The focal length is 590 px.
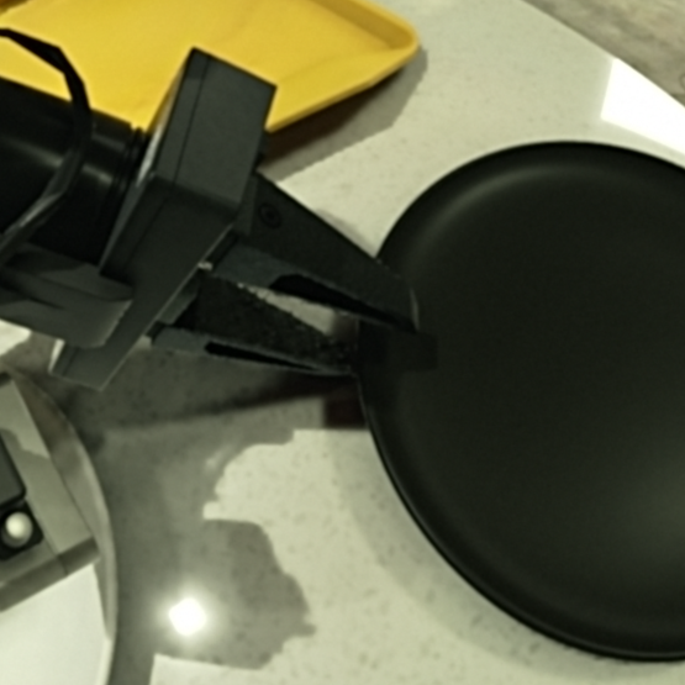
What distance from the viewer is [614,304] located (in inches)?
8.11

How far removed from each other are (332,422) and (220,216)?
4.10 inches

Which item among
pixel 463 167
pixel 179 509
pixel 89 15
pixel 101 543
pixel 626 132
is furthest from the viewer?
pixel 89 15

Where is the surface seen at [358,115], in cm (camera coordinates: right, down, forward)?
(1.1, -11.2, 27.9)

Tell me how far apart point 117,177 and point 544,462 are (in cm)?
14.8

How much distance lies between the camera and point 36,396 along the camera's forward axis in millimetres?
185

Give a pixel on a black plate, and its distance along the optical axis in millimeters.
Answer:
[625,298], 207 millimeters

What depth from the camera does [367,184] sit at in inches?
9.97

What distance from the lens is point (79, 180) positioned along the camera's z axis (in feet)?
0.39

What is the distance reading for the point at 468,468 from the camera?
177 mm

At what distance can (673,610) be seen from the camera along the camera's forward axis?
147 millimetres

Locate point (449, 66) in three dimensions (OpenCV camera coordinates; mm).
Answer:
(63, -151, 298)

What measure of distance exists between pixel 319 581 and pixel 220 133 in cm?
13.0

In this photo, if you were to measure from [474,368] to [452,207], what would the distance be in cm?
6.7

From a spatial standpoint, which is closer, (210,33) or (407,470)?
(407,470)

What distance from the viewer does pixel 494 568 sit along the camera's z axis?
0.16 m

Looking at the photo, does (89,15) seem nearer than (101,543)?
No

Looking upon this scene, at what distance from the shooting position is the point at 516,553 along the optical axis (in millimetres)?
161
